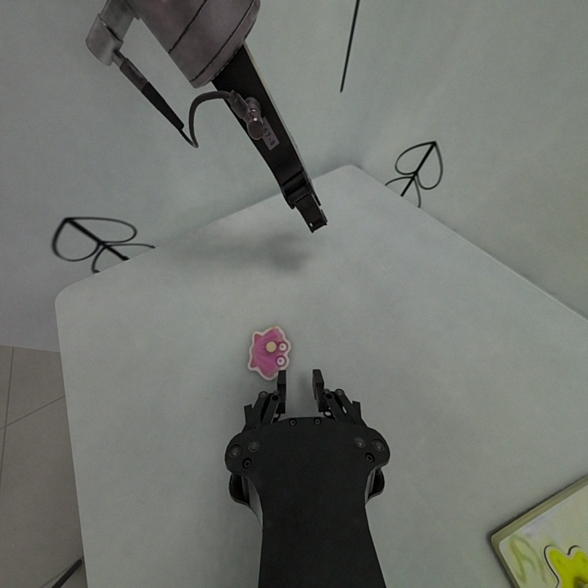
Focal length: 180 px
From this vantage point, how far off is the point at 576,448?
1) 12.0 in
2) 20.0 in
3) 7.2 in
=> 3
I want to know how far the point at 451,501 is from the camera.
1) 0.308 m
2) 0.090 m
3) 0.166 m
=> 3
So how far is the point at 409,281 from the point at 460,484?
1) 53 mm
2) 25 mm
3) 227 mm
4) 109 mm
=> 3
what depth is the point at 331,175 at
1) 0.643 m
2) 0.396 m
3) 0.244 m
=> 2
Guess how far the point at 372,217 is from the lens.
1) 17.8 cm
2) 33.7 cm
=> 2
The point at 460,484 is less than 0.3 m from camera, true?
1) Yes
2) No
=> 1
